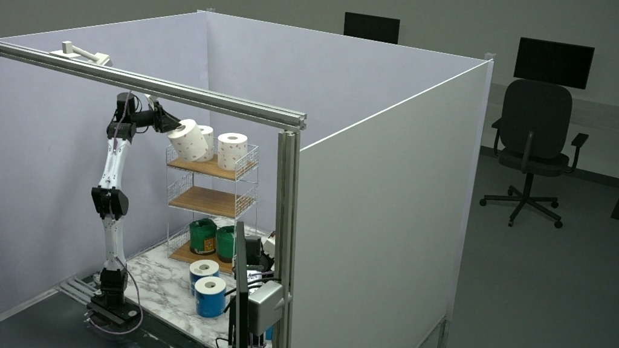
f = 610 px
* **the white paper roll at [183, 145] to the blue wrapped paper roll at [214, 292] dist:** 0.53 m.
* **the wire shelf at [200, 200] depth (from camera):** 2.43 m.
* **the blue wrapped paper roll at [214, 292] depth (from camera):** 2.10 m.
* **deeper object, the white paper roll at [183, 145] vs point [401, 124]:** The white paper roll at [183, 145].
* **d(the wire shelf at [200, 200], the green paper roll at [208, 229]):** 0.13 m.
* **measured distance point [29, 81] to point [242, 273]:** 1.39 m.
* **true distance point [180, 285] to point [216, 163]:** 0.49 m.
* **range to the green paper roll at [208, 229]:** 2.46 m.
